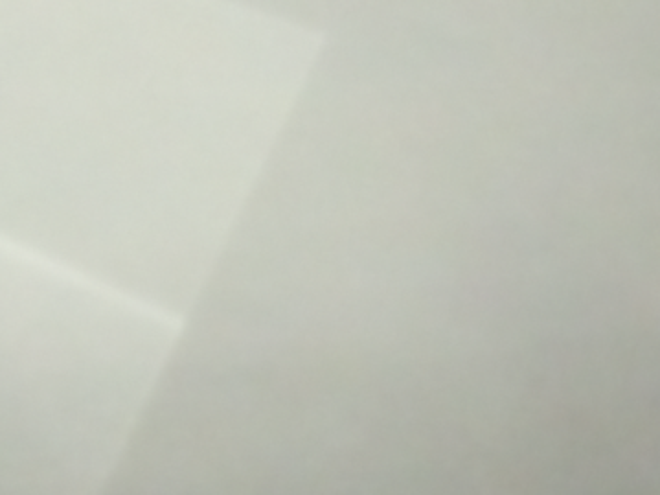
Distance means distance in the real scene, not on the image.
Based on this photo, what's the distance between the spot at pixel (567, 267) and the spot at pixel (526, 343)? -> Roughly 0.9 centimetres in a straight line.
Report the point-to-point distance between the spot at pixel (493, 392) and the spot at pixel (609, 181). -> Straight line: 2.6 centimetres.
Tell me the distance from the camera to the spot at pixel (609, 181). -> Close to 10.4 centimetres.
